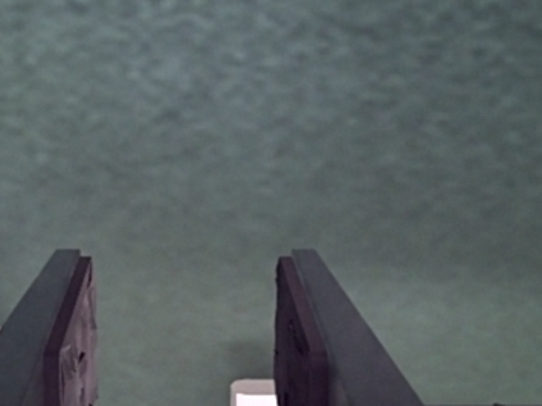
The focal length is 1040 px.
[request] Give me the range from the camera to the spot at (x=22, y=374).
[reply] approx. 110 millimeters
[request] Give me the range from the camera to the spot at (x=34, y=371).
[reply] approx. 112 millimeters
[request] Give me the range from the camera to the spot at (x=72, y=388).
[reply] approx. 129 millimeters
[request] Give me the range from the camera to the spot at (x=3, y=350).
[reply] approx. 117 millimeters
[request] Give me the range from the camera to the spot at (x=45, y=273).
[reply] approx. 147 millimeters
